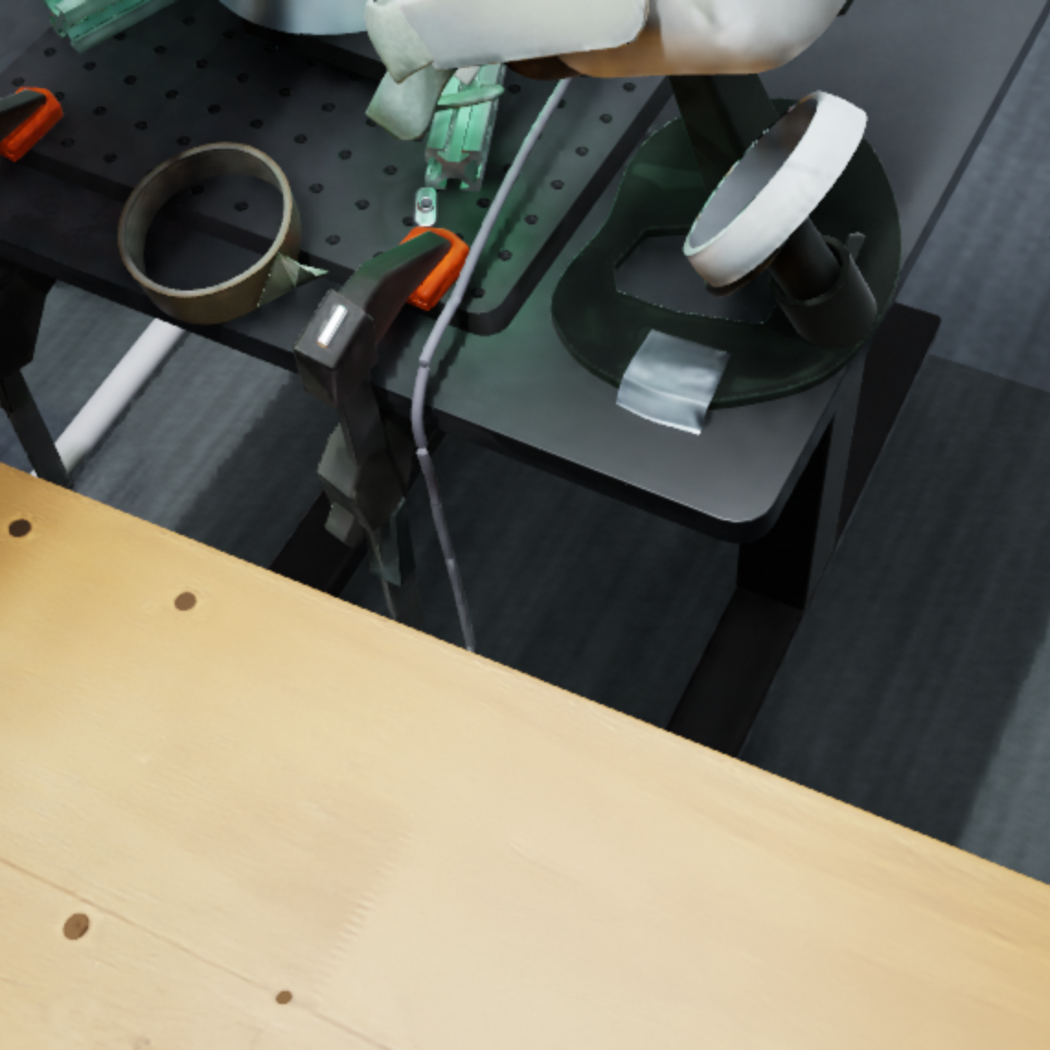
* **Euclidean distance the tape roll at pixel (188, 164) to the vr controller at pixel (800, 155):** 12.0 inches
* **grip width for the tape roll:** 3.1 inches
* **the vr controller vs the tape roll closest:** the vr controller
